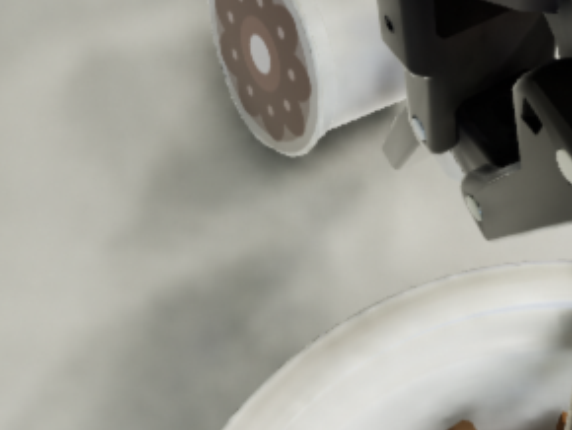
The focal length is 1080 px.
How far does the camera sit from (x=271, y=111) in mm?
252

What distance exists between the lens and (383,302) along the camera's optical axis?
19.1 centimetres

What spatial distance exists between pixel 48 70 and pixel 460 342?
13.4 centimetres

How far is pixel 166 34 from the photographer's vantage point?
28.1 centimetres

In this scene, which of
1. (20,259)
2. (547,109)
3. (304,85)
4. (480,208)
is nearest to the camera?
(547,109)

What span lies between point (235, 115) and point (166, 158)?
0.02m

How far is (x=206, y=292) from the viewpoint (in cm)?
25.2

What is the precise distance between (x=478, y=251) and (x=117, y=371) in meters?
0.09

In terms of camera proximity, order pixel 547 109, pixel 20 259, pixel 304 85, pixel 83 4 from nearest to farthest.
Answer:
1. pixel 547 109
2. pixel 304 85
3. pixel 20 259
4. pixel 83 4

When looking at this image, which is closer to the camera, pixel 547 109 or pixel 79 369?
pixel 547 109

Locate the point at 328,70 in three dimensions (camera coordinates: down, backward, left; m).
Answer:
(-0.031, -0.229, -0.009)

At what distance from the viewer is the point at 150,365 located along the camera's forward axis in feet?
0.80

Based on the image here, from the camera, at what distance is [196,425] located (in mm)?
239

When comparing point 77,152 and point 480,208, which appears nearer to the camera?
point 480,208

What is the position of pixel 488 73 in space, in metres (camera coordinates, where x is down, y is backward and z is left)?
(-0.025, -0.187, -0.036)

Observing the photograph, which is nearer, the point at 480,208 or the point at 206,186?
the point at 480,208

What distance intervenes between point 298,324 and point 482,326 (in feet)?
0.20

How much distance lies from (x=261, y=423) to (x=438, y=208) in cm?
9.9

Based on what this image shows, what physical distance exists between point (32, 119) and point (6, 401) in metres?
0.07

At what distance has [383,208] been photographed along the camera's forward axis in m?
0.26

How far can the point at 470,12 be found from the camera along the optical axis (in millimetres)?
178

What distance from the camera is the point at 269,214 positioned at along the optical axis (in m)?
0.26

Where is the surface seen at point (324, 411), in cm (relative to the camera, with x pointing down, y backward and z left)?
(3.4, -19.1, -0.7)
